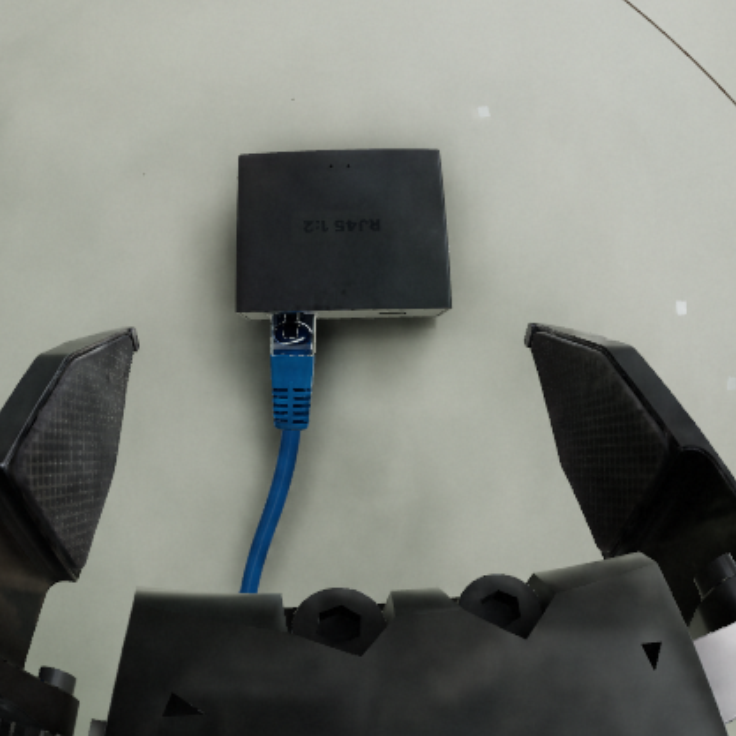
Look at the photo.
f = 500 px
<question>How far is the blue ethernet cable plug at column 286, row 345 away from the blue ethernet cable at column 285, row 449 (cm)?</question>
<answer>Approximately 2.9cm</answer>
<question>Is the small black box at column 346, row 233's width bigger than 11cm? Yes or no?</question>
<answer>No</answer>
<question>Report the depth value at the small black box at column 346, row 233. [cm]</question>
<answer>Approximately 12.7cm</answer>
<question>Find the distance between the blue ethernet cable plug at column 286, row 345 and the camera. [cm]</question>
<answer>Approximately 13.4cm</answer>
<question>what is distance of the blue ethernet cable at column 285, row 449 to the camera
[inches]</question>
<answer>Approximately 5.3in</answer>
